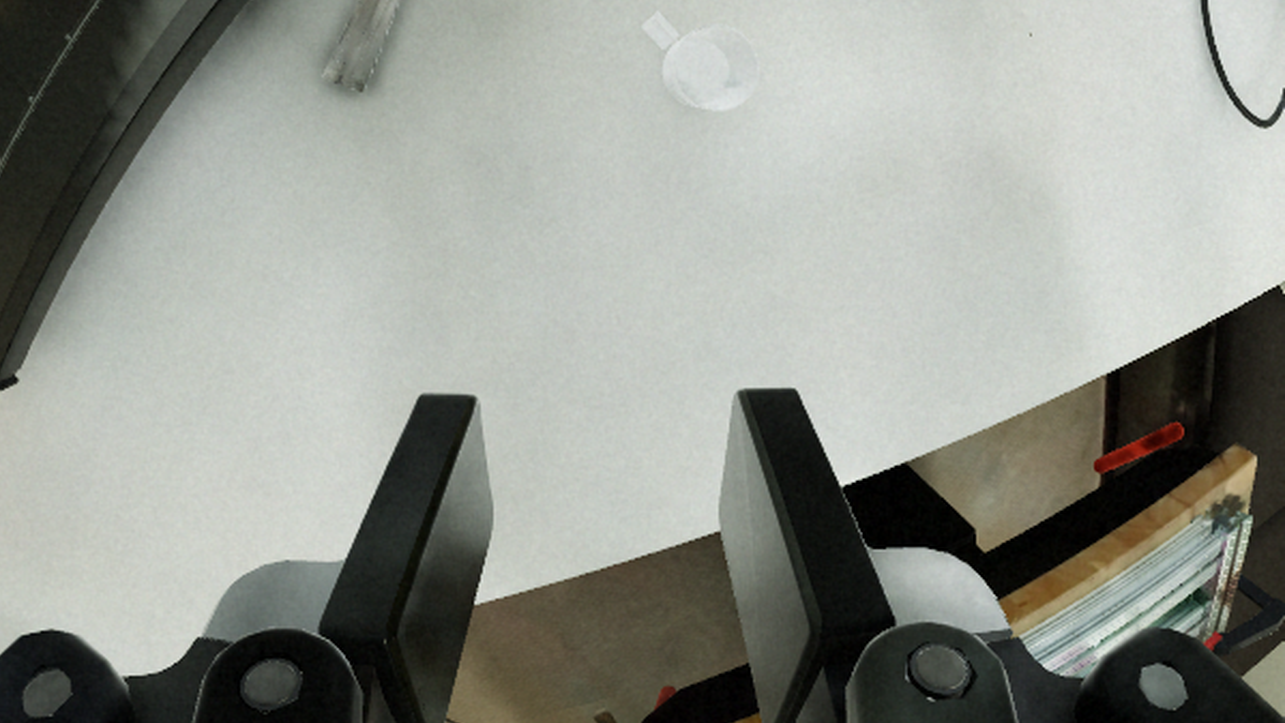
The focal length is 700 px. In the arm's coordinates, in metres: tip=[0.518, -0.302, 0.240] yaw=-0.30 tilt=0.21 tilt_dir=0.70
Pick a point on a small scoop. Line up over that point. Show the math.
Small scoop: at (711, 65)
Spot straight below the gripper: (543, 216)
Offset right in the picture ≈ 0.070 m
Offset up in the picture ≈ 0.065 m
Picture right, in the arm's axes = (cos(yaw), sin(yaw)) = (cos(-0.30), sin(-0.30)) = (0.955, -0.296)
Picture up, in the arm's axes = (-sin(yaw), cos(yaw)) = (0.296, 0.955)
Move = offset right × picture right + offset up × picture up = 0.070 × (0.955, -0.296) + 0.065 × (0.296, 0.955) = (0.086, 0.041) m
Target = tip + move = (0.518, -0.302) + (0.086, 0.041) = (0.604, -0.261) m
Distance to move = √(0.086² + 0.041²) = 0.095 m
Lined up before moving (within 0.02 m)? 0.095 ≥ 0.02, so no
